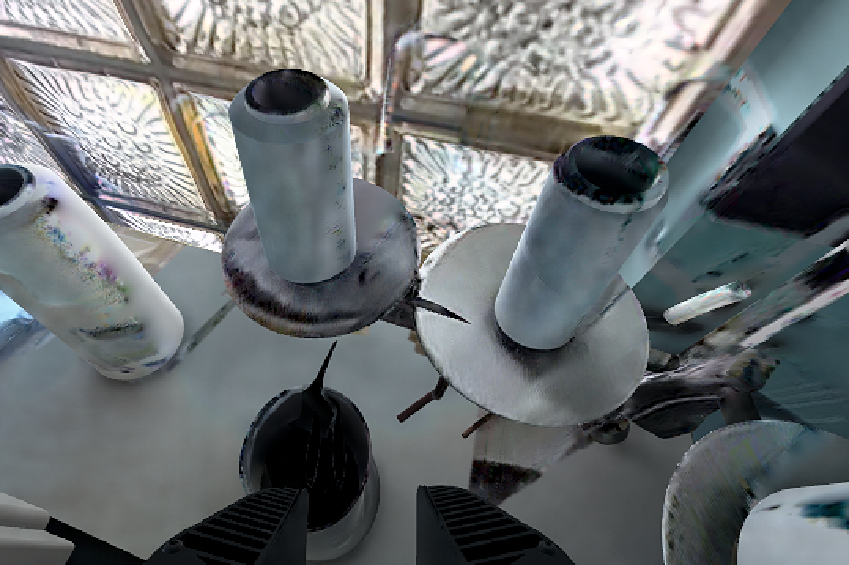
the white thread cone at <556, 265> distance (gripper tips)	11.2 cm
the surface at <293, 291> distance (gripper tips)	13.9 cm
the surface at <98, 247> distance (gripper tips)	21.8 cm
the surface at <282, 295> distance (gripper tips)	13.8 cm
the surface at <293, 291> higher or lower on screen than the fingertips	higher
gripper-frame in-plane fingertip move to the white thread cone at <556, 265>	7.3 cm right, 8.2 cm up
